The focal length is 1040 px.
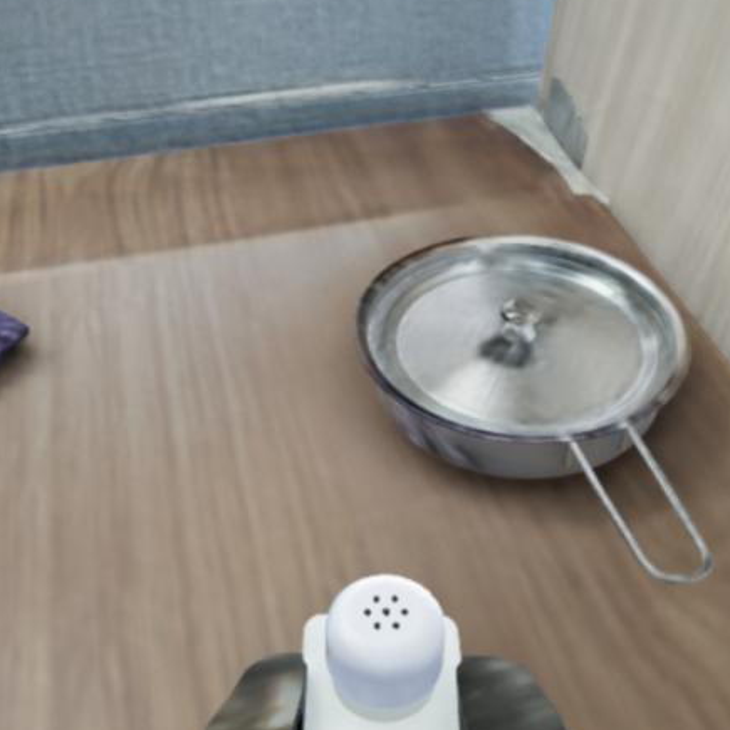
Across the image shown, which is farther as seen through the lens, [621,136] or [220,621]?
[621,136]

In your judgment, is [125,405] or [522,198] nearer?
[125,405]

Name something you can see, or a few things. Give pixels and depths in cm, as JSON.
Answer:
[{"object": "silver pan", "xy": [583, 450], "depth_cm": 30.7}]

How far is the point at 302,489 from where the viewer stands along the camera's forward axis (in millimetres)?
319

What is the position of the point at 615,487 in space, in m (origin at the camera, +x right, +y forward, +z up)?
(0.076, 0.318, -0.037)

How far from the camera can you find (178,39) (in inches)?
18.10

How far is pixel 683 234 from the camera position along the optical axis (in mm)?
378

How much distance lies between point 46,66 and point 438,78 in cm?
18.3

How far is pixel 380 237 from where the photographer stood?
0.424m

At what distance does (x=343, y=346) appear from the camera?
1.216 feet

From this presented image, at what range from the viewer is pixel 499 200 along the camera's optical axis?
0.444 metres

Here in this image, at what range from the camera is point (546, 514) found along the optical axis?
310mm

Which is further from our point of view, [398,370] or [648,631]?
[398,370]

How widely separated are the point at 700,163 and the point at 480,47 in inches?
6.86

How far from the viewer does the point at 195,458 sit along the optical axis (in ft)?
1.081

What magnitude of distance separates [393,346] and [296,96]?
0.649 ft

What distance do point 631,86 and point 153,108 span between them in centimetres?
21.5

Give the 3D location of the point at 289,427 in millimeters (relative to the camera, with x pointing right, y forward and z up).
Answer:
(-24, 340, -20)
